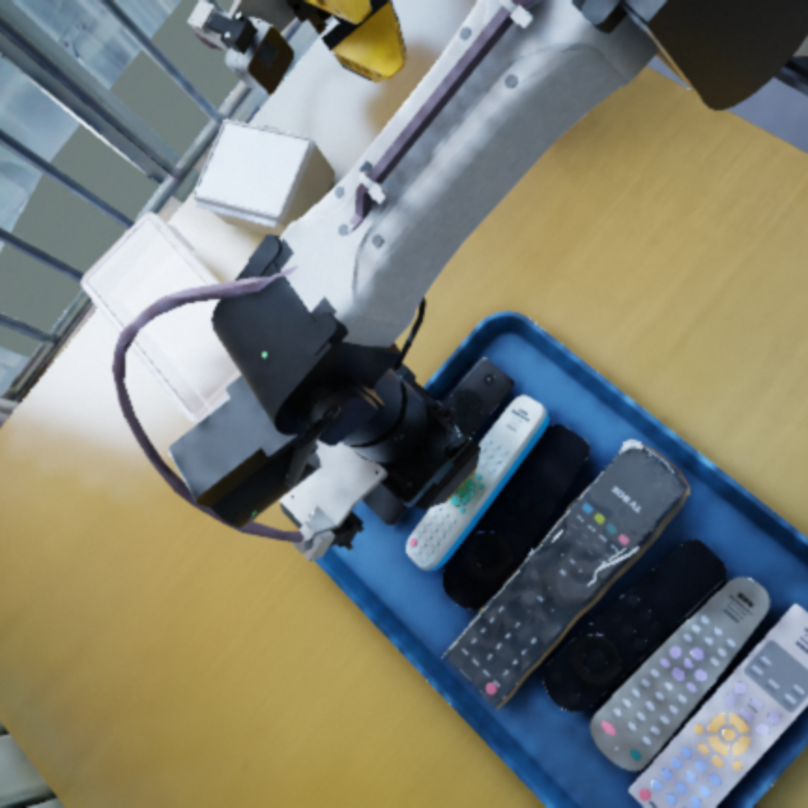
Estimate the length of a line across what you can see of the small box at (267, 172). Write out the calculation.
Actual size ≈ 9.5 cm
Edges: (246, 228), (284, 131)
Apparent size = √((284 − 246)² + (228 − 131)²) = 104 px
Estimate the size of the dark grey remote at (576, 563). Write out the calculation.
Actual size ≈ 21.8 cm
Edges: (469, 686), (667, 460)
Apparent size = √((667 − 469)² + (686 − 460)²) = 300 px
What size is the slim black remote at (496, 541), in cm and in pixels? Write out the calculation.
Actual size ≈ 15.6 cm
Edges: (456, 602), (572, 430)
Apparent size = √((572 − 456)² + (602 − 430)²) = 207 px
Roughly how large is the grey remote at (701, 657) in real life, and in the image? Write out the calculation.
Actual size ≈ 15.7 cm
Edges: (604, 755), (766, 593)
Apparent size = √((766 − 604)² + (755 − 593)²) = 229 px
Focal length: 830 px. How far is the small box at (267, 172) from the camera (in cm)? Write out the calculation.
Distance from the camera = focal length × actual size ÷ apparent size = 830 × 9.5 ÷ 104 = 75.8 cm
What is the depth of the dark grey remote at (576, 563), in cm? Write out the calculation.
Distance from the camera = focal length × actual size ÷ apparent size = 830 × 21.8 ÷ 300 = 60.3 cm
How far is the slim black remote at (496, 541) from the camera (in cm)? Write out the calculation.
Distance from the camera = focal length × actual size ÷ apparent size = 830 × 15.6 ÷ 207 = 62.6 cm
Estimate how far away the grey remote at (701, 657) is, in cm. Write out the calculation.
Distance from the camera = focal length × actual size ÷ apparent size = 830 × 15.7 ÷ 229 = 56.9 cm
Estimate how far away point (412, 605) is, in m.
0.648
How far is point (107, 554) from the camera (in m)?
0.737
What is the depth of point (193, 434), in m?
0.458
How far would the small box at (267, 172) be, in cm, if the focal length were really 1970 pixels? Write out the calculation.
Distance from the camera = focal length × actual size ÷ apparent size = 1970 × 9.5 ÷ 104 = 180.0 cm
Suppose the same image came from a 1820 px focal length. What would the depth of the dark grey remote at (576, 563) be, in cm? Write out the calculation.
Distance from the camera = focal length × actual size ÷ apparent size = 1820 × 21.8 ÷ 300 = 132.3 cm
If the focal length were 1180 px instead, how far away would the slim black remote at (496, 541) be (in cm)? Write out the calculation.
Distance from the camera = focal length × actual size ÷ apparent size = 1180 × 15.6 ÷ 207 = 88.9 cm
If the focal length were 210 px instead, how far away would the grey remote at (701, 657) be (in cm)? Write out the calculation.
Distance from the camera = focal length × actual size ÷ apparent size = 210 × 15.7 ÷ 229 = 14.4 cm
